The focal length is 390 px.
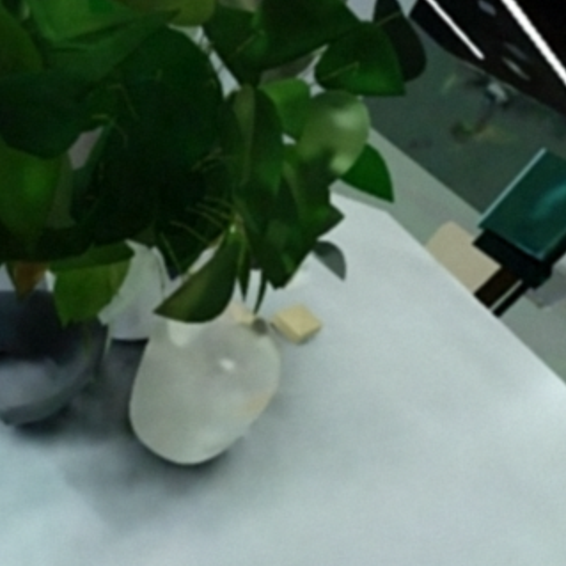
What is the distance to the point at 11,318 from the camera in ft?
1.00

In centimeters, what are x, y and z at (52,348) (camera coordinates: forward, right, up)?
(30.3, -19.3, -5.6)

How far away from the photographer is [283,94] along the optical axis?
253mm

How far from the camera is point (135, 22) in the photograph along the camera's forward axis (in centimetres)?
18.5

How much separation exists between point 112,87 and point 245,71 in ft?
0.45

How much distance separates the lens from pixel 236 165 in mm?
239

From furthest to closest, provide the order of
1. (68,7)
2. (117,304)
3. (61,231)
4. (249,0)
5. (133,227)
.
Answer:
(249,0) → (117,304) → (133,227) → (61,231) → (68,7)

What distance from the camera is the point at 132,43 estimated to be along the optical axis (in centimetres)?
16.9

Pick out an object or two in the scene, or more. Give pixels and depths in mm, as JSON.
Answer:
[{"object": "green plant", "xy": [75, 188], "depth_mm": 190}]

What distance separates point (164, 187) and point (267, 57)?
103 millimetres

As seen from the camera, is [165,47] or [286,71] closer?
[165,47]

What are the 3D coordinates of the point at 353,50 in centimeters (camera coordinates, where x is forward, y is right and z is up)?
(29.6, 4.1, 13.9)

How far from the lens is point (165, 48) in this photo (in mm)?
213

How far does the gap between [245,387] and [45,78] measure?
0.620ft

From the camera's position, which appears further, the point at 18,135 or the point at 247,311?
the point at 247,311

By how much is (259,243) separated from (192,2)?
14.8 centimetres

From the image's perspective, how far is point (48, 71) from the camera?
0.14 metres

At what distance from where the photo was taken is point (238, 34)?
30.1 cm
